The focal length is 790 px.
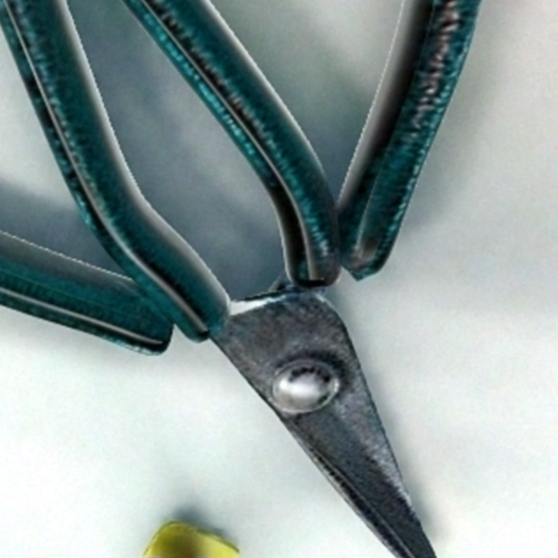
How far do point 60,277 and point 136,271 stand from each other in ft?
0.040

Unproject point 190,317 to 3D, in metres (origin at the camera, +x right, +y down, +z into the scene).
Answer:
(-0.013, 0.006, 0.119)

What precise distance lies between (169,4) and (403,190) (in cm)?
4.0

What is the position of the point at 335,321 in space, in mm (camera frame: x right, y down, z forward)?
(9, 7, 125)

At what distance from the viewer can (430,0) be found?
101 mm

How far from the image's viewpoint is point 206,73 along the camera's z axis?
0.333 ft

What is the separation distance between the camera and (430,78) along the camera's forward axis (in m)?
0.105

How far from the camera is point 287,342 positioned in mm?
127

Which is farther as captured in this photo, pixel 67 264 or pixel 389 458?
pixel 389 458

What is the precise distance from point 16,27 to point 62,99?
10mm

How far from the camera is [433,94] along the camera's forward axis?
10.6 cm

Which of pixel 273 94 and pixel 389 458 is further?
pixel 389 458

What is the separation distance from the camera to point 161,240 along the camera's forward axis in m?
0.115

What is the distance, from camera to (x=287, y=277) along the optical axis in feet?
0.412

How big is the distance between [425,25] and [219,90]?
26mm

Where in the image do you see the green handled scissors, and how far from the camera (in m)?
(314, 396), 0.131 m

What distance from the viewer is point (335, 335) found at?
0.127 metres
